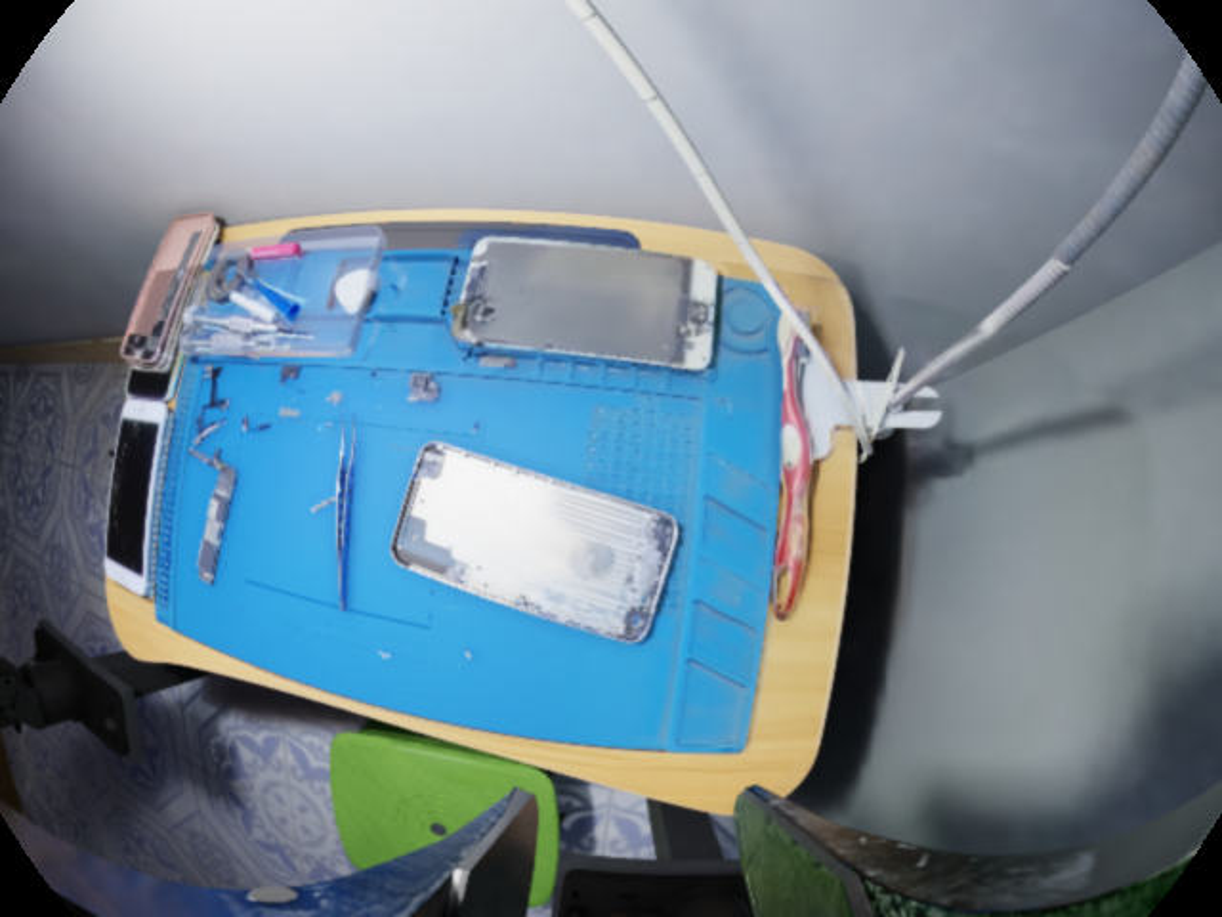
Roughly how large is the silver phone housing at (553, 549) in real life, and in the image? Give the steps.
True size: about 15.9 cm
Edges: (403, 502), (664, 584)
Apparent size = sqrt((664 - 403)^2 + (584 - 502)^2) = 274 px
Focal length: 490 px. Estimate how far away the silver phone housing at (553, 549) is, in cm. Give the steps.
Distance from the camera = focal length * true size / apparent size = 490 * 15.9 / 274 = 28.4 cm
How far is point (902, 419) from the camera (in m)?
0.269
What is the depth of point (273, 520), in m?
0.270
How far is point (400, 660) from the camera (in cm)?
26.1
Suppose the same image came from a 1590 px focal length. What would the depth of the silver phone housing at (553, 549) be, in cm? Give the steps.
Distance from the camera = focal length * true size / apparent size = 1590 * 15.9 / 274 = 92.3 cm
